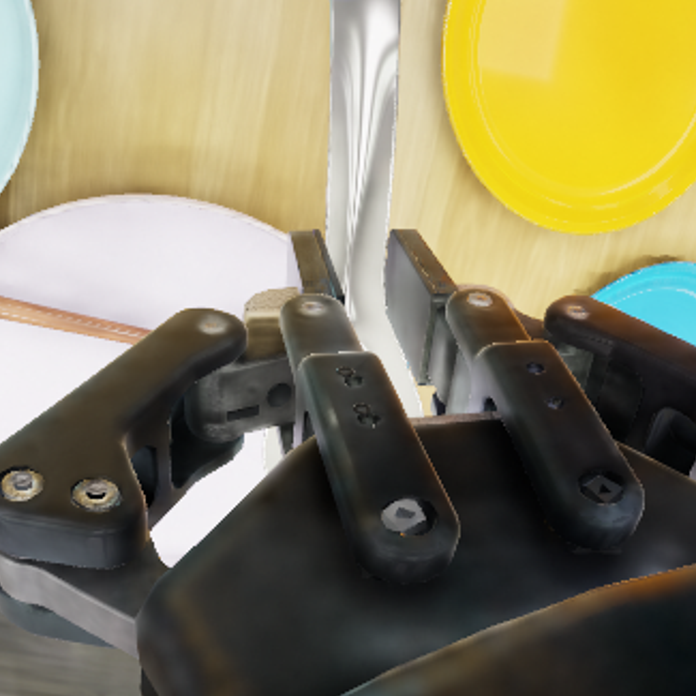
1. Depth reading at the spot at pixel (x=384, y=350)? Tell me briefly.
The depth of the spot at pixel (x=384, y=350) is 19.2 cm.
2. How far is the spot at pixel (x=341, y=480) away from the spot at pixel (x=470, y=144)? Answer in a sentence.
The distance from the spot at pixel (x=341, y=480) to the spot at pixel (x=470, y=144) is 24.9 cm.
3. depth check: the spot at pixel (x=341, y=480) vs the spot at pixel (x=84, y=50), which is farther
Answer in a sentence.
Seen from the camera, of the spot at pixel (x=341, y=480) and the spot at pixel (x=84, y=50) the further one is the spot at pixel (x=84, y=50).
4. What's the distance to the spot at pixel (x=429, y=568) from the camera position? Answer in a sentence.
The range from the camera to the spot at pixel (x=429, y=568) is 7.5 cm.
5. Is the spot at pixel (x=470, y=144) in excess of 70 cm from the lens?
no
